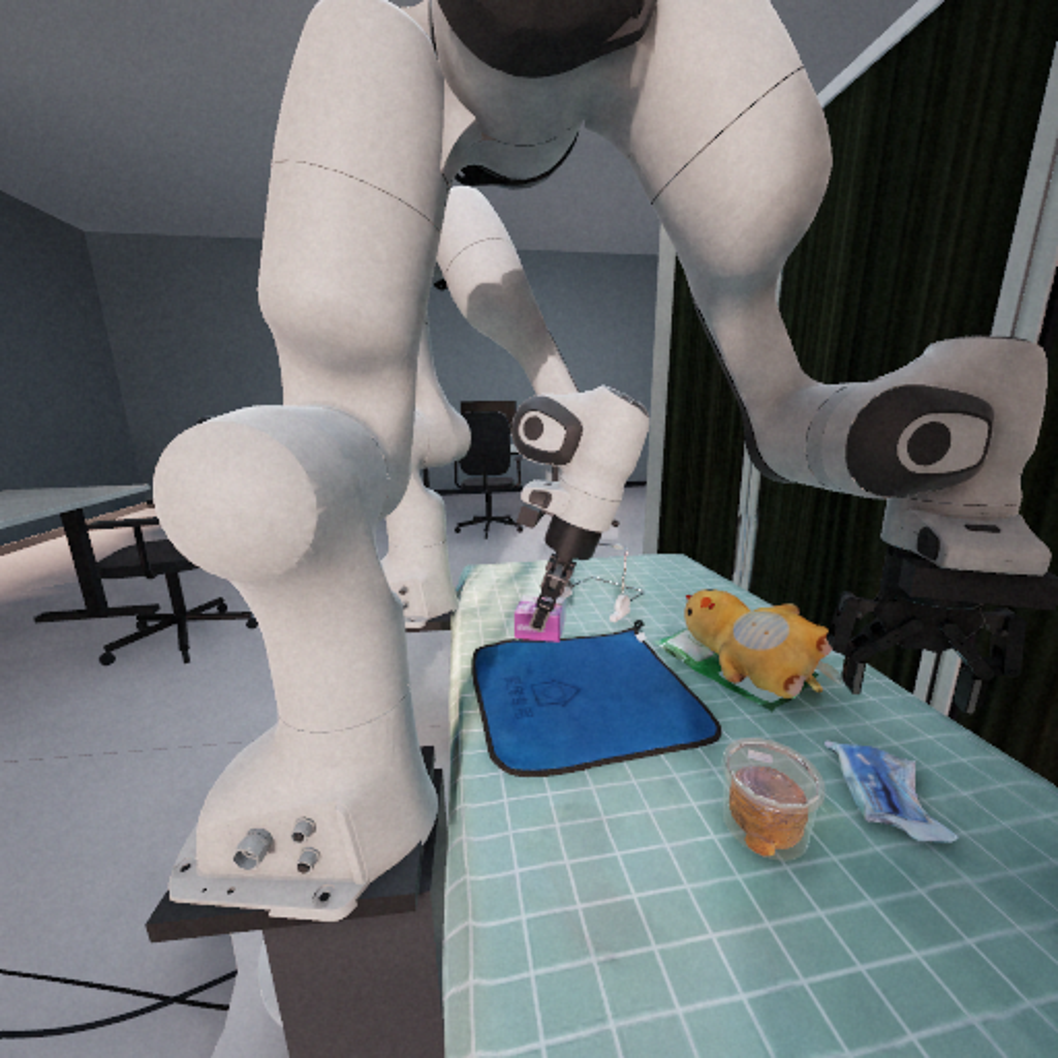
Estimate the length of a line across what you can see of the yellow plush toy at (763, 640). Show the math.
Actual size ≈ 11.4 cm
Edge pixels: (755, 685), (770, 608)
Size in the image = √((770 - 755)² + (685 - 608)²) = 78 px
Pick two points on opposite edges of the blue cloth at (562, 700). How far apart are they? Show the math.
Actual size ≈ 29.7 cm
Edge pixels: (481, 717), (679, 678)
Size in the image = √((679 - 481)² + (717 - 678)²) = 202 px
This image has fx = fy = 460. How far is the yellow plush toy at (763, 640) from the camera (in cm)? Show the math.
Distance = focal length · actual size / size in the image = 460 · 11.4 / 78 = 67.2 cm
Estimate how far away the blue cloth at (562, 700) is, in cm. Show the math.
Distance = focal length · actual size / size in the image = 460 · 29.7 / 202 = 67.6 cm
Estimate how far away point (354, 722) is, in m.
0.365
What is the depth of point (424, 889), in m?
0.393
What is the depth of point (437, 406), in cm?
82.3
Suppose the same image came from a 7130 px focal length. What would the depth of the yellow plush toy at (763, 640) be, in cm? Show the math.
Distance = focal length · actual size / size in the image = 7130 · 11.4 / 78 = 1042.1 cm
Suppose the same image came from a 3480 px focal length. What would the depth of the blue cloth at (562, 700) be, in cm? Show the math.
Distance = focal length · actual size / size in the image = 3480 · 29.7 / 202 = 511.7 cm
